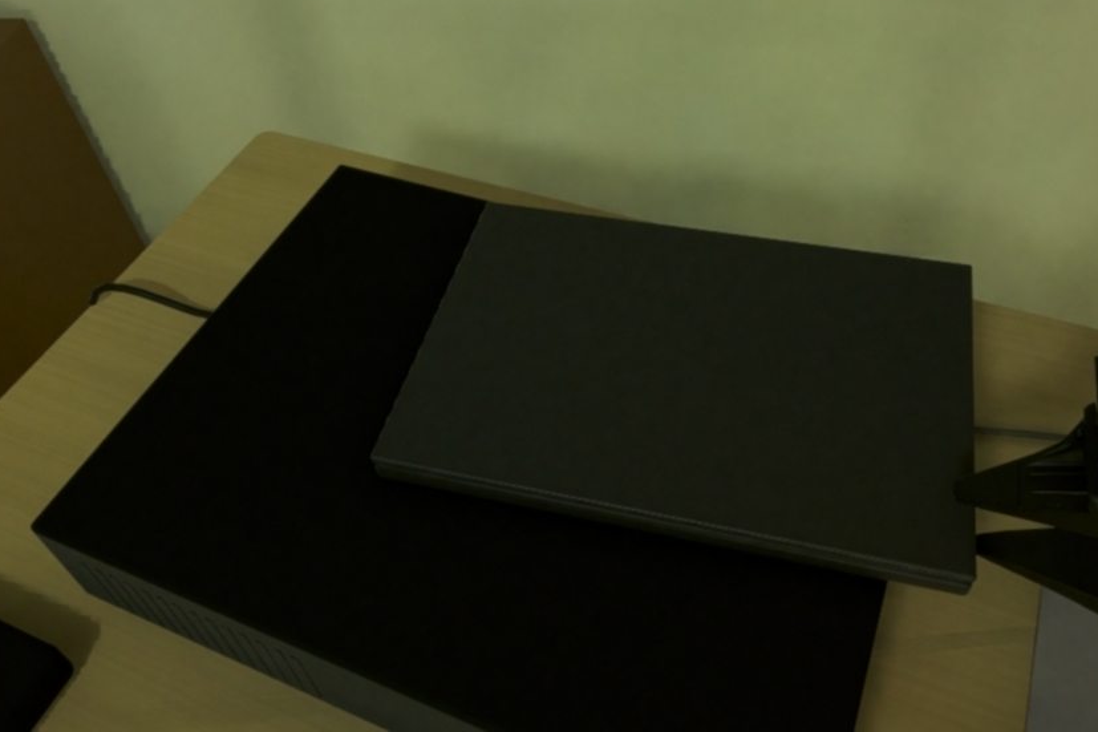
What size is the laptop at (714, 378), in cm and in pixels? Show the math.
Actual size ≈ 33.8 cm
Edges: (432, 321), (974, 432)
Size in pixels = √((974 - 432)² + (432 - 321)²) = 553 px
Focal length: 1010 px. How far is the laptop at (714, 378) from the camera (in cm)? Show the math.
Depth = focal length · actual size / size in pixels = 1010 · 33.8 / 553 = 61.7 cm
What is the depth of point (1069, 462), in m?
0.486
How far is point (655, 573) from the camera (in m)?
0.557
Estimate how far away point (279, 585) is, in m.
0.569
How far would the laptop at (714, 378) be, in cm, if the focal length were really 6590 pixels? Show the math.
Depth = focal length · actual size / size in pixels = 6590 · 33.8 / 553 = 402.8 cm
